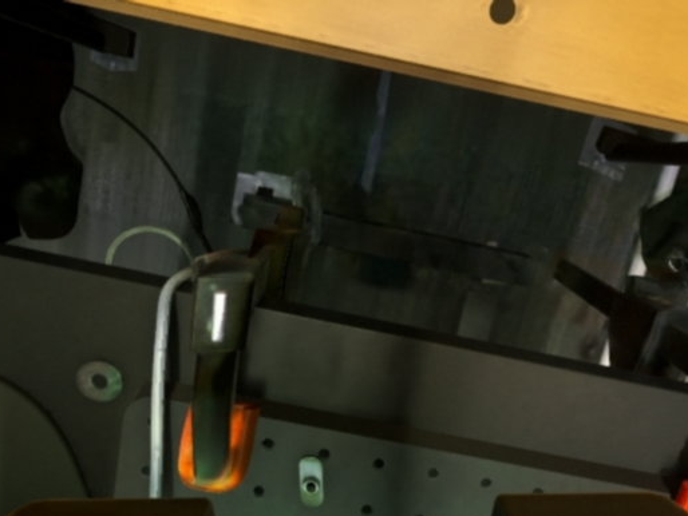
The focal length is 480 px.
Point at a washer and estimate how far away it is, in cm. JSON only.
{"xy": [114, 378], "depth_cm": 21.6}
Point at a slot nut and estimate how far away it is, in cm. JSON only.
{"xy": [312, 472], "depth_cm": 21.6}
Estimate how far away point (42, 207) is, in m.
1.018
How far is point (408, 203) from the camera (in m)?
1.049
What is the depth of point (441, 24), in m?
0.174
